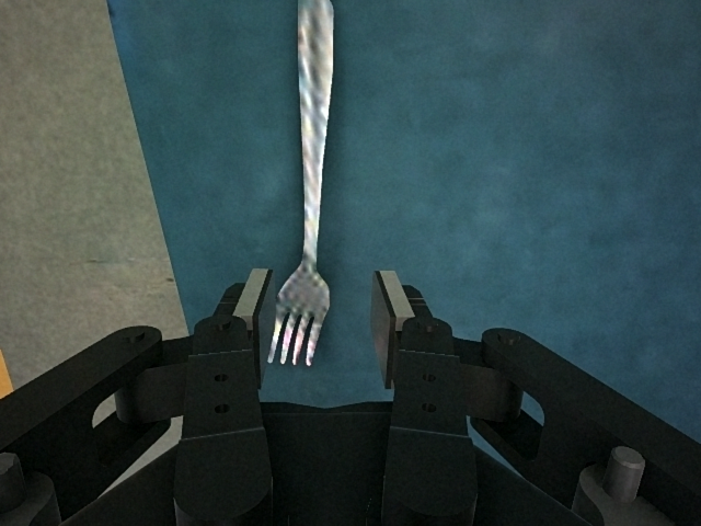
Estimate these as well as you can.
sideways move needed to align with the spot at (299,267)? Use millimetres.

12mm left

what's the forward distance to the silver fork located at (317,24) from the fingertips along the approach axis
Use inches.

around 3.1in

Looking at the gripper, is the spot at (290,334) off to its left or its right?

left

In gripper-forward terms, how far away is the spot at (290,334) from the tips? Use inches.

around 3.1in

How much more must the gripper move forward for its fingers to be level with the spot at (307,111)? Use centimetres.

around 7.6cm

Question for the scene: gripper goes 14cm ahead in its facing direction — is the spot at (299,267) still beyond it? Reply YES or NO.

NO

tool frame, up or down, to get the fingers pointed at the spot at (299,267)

down

